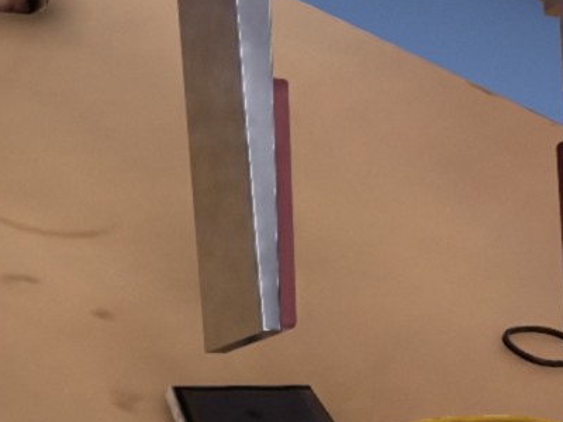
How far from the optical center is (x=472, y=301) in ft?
1.53

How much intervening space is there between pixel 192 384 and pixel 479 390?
7.5cm

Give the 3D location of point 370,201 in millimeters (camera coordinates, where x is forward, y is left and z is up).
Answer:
(504, -26, 3)

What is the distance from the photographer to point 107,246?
0.44m

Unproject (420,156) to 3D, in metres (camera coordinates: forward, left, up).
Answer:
(0.541, -0.043, 0.017)

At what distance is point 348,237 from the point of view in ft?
1.58

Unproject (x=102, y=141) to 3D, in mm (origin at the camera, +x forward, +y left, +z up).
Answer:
(495, 50, 19)

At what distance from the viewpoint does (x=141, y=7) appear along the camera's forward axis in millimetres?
588

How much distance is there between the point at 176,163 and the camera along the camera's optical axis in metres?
0.49

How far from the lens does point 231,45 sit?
0.944 ft

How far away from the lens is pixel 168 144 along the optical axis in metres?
0.50

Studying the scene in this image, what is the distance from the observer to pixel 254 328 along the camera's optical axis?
10.99 inches

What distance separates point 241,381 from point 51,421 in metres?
0.05

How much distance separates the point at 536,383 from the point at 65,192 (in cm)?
13.2

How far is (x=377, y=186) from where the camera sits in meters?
0.52
